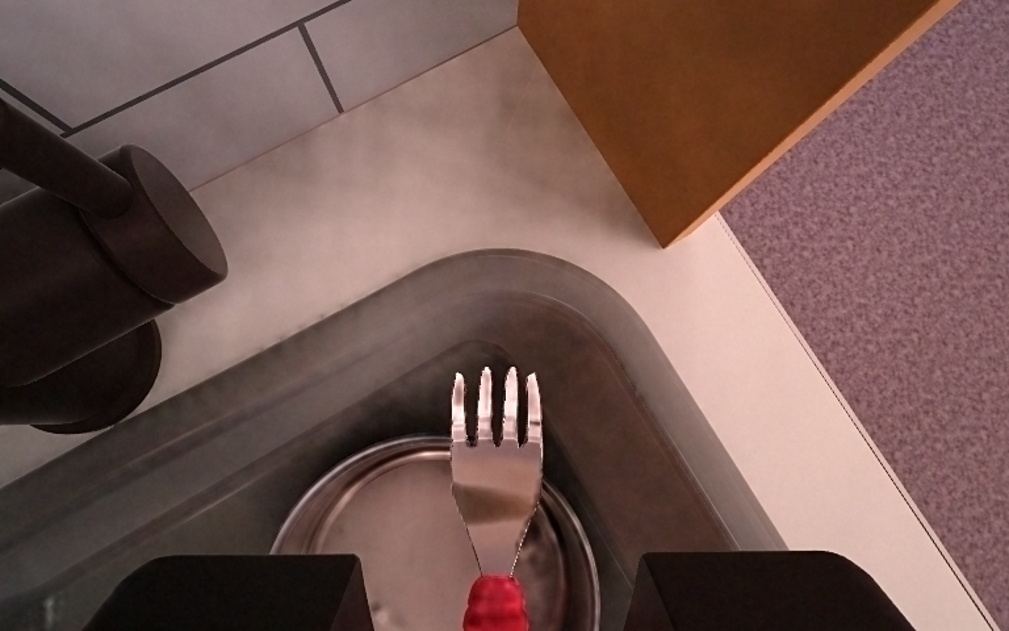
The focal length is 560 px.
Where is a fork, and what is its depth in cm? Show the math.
Position in the image: (488, 500)
Opposite edges: (453, 498), (539, 498)
Apparent size = 539 - 453 = 86 px
True size ≈ 2.4 cm
Depth = focal length × true size / apparent size = 560 × 2.4 / 86 = 15.6 cm
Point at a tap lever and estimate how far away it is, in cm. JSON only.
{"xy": [147, 213], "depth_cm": 9.3}
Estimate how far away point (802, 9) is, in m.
0.074
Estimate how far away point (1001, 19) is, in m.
0.909
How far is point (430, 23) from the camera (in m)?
0.139
